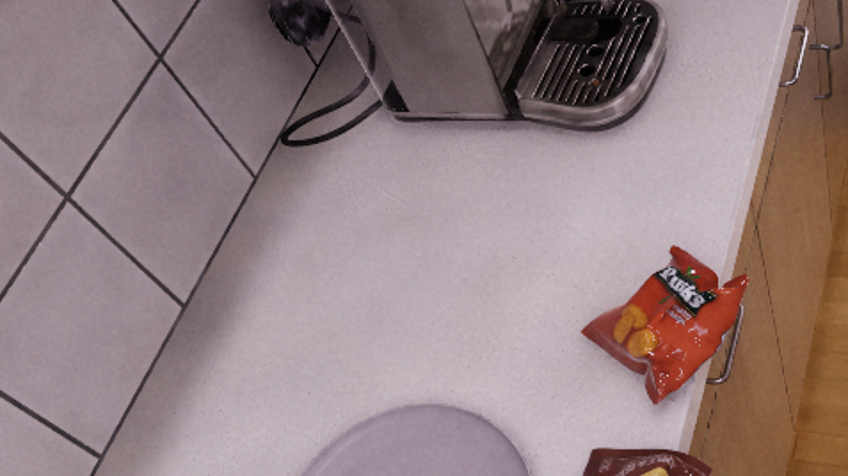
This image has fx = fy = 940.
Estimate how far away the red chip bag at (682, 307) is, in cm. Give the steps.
Actual size ~ 11.8 cm
Endpoints: (625, 365), (716, 274)
Size in the image = sqrt((716 - 625)**2 + (365 - 274)**2) = 129 px
Distance from the camera = focal length * actual size / size in the image = 940 * 11.8 / 129 = 86.0 cm
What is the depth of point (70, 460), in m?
0.999
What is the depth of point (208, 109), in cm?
112.7
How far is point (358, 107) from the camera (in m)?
1.233
